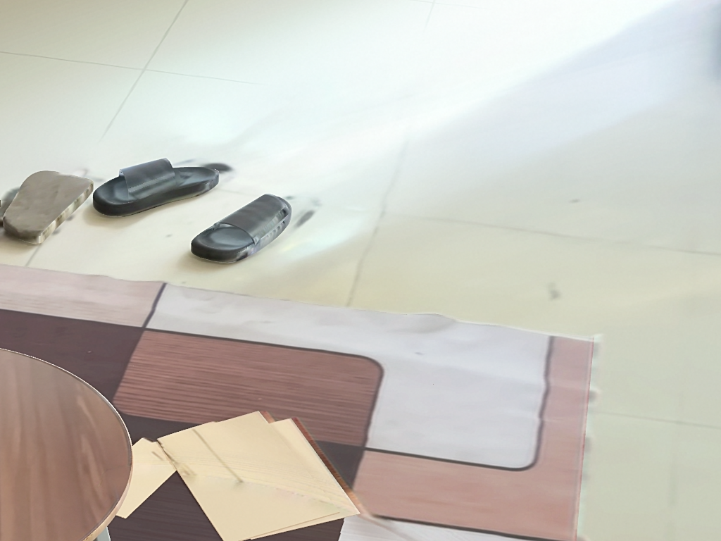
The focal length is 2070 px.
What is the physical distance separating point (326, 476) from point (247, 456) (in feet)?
0.458

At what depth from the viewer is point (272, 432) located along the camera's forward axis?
11.621 ft

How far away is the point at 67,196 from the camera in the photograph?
4185 mm

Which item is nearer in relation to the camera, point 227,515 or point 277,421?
point 227,515

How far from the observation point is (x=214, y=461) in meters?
3.456

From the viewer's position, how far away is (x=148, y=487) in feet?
11.115

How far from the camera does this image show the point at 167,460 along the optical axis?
11.341 ft

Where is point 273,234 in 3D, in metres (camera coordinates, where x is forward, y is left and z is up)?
(4.113, 0.173, 0.072)

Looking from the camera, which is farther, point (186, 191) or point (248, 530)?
point (186, 191)

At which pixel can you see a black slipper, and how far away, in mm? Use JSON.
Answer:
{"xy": [147, 190], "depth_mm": 4205}

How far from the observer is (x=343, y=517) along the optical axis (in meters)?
3.350

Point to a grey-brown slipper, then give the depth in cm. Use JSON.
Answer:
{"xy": [28, 221], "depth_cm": 408.5}

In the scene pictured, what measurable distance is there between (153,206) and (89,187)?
0.139 m

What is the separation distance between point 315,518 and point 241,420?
299 millimetres

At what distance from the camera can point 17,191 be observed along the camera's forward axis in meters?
4.193

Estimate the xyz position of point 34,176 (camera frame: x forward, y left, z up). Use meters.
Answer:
(4.249, 0.671, 0.193)

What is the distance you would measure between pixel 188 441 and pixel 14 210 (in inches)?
33.11

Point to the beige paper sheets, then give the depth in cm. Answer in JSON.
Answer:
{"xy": [255, 462], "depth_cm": 346.2}

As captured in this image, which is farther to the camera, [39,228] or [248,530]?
[39,228]

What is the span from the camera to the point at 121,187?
13.891 feet
